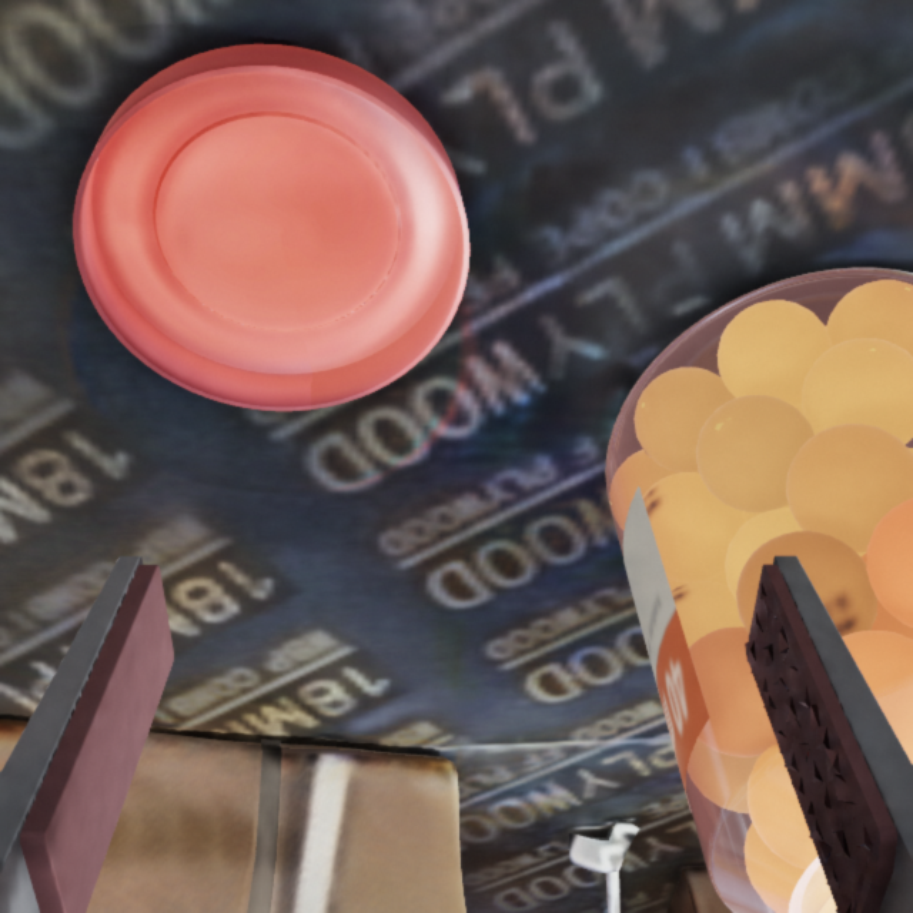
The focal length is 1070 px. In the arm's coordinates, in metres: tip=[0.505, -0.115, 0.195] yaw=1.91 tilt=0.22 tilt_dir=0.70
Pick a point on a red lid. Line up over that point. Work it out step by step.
Red lid: at (341, 260)
Spot straight below the gripper: (403, 83)
Offset right in the image ≈ -0.023 m
Offset up in the image ≈ -0.060 m
Image right, in the arm's axes = (cos(yaw), sin(yaw)) = (cos(1.91), sin(1.91)) = (-0.333, 0.943)
Image up, in the arm's axes = (-sin(yaw), cos(yaw)) = (-0.943, -0.333)
Move = offset right × image right + offset up × image up = -0.023 × (-0.333, 0.943) + (-0.060) × (-0.943, -0.333) = (0.064, -0.002) m
Goal = tip + move = (0.505, -0.115) + (0.064, -0.002) = (0.569, -0.117) m
Distance to move = √(0.064² + (-0.002)²) = 0.064 m
Lined up before the move (within 0.02 m)? 0.064 ≥ 0.02, so no
